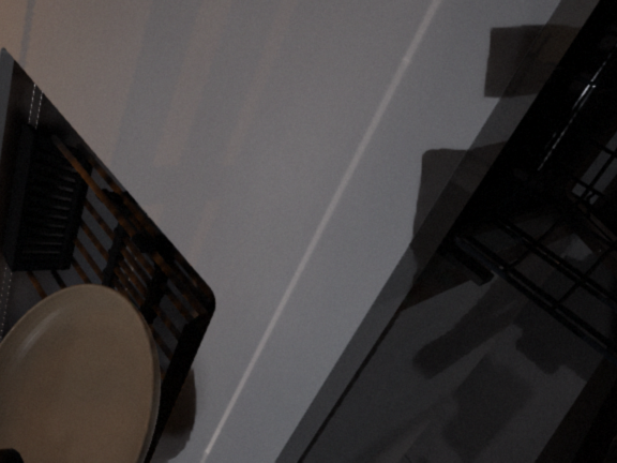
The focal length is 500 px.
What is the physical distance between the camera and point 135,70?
0.381m

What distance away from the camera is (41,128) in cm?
61.1

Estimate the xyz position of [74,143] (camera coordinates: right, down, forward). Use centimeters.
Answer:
(-30.2, -11.4, 65.2)

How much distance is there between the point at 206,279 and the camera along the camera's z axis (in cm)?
35.1

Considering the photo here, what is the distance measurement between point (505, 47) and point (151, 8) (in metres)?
0.262

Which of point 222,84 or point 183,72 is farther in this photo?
point 183,72

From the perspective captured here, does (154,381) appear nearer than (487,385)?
Yes

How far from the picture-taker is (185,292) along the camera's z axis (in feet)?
1.543

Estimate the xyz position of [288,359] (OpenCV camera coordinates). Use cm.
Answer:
(-1.2, 7.9, 30.6)

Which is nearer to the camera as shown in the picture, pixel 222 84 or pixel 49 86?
pixel 222 84

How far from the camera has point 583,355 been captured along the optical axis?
968 millimetres

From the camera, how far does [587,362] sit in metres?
0.964

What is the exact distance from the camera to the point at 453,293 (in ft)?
1.509

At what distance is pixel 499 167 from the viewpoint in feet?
2.872

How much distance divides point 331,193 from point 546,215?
64.8 cm

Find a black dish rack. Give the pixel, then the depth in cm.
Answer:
(13, 242), 67.4 cm

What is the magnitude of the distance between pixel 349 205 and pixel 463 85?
0.083 m

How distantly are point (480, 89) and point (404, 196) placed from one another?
5.9 centimetres
